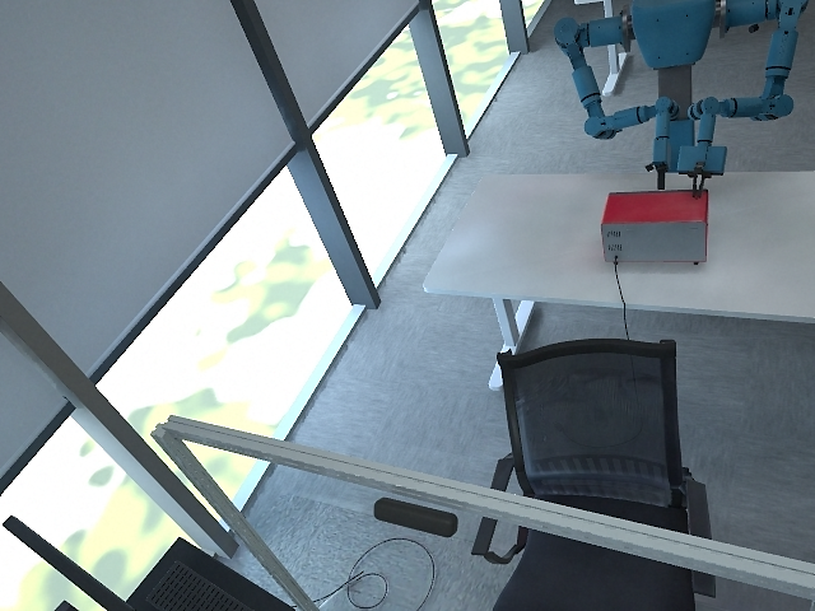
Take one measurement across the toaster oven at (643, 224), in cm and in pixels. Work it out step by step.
Actual size ~ 33.3 cm
Edge pixels: (601, 224), (707, 224)
Apparent size = 707 - 601 = 106 px
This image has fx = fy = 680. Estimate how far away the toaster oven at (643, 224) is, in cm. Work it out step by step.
Depth = focal length * actual size / apparent size = 680 * 33.3 / 106 = 213.6 cm
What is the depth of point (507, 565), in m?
2.51
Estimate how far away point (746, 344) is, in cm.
291.8
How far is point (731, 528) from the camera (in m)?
2.38
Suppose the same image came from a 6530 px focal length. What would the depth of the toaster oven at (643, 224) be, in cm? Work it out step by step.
Depth = focal length * actual size / apparent size = 6530 * 33.3 / 106 = 2051.4 cm
